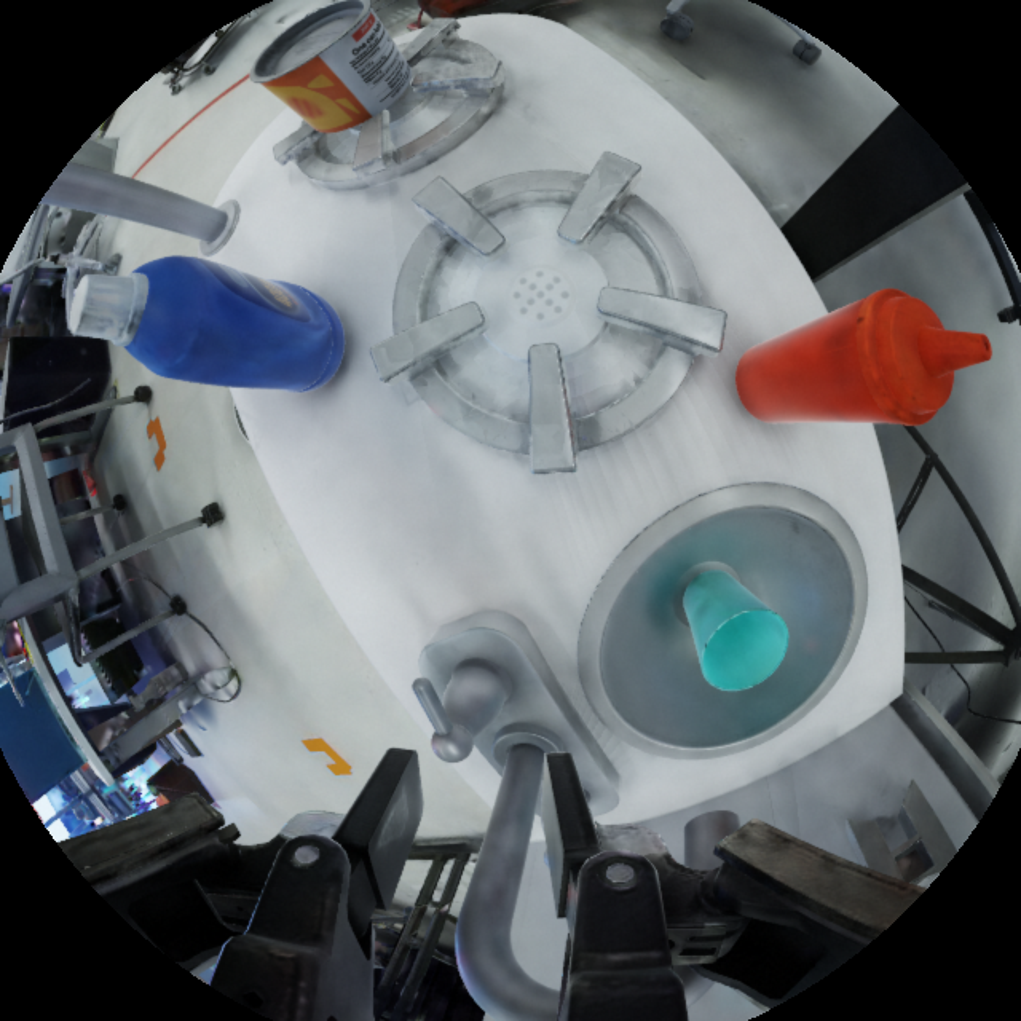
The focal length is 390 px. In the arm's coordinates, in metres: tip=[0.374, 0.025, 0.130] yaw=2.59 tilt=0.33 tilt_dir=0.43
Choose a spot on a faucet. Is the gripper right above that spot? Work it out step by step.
Faucet: at (512, 828)
Where the gripper would land: (534, 609)
Offset right in the picture: about 0.004 m
Offset up in the picture: about -0.068 m
Picture right, in the arm's axes = (cos(yaw), sin(yaw)) = (cos(2.59), sin(2.59)) = (-0.852, 0.524)
Picture up, in the arm's axes = (-sin(yaw), cos(yaw)) = (-0.524, -0.852)
Move = offset right * picture right + offset up * picture up = 0.004 * (-0.852, 0.524) + (-0.068) * (-0.524, -0.852) = (0.032, 0.060) m
New position = tip + move = (0.374, 0.025) + (0.032, 0.060) = (0.406, 0.085) m
Distance to move = sqrt(0.032^2 + 0.060^2) = 0.068 m
Lined up (within 0.02 m)? 0.068 >= 0.02, so no
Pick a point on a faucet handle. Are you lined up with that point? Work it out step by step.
Faucet handle: at (471, 701)
Where the gripper would land: (534, 609)
Offset right in the picture: about -0.020 m
Offset up in the picture: about -0.025 m
Picture right, in the arm's axes = (cos(yaw), sin(yaw)) = (cos(2.59), sin(2.59)) = (-0.852, 0.524)
Picture up, in the arm's axes = (-sin(yaw), cos(yaw)) = (-0.524, -0.852)
Move = offset right * picture right + offset up * picture up = -0.020 * (-0.852, 0.524) + (-0.025) * (-0.524, -0.852) = (0.030, 0.011) m
New position = tip + move = (0.374, 0.025) + (0.030, 0.011) = (0.404, 0.036) m
Distance to move = sqrt(0.030^2 + 0.011^2) = 0.032 m
Lined up (within 0.02 m)? 0.032 >= 0.02, so no
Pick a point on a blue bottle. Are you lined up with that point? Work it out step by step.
Blue bottle: at (259, 329)
Where the gripper would land: (534, 609)
Offset right in the picture: about -0.094 m
Offset up in the picture: about 0.124 m
Picture right, in the arm's axes = (cos(yaw), sin(yaw)) = (cos(2.59), sin(2.59)) = (-0.852, 0.524)
Picture up, in the arm's axes = (-sin(yaw), cos(yaw)) = (-0.524, -0.852)
Move = offset right * picture right + offset up * picture up = -0.094 * (-0.852, 0.524) + 0.124 * (-0.524, -0.852) = (0.015, -0.155) m
New position = tip + move = (0.374, 0.025) + (0.015, -0.155) = (0.389, -0.130) m
Distance to move = sqrt(0.015^2 + (-0.155)^2) = 0.156 m
Lined up (within 0.02 m)? 0.156 >= 0.02, so no
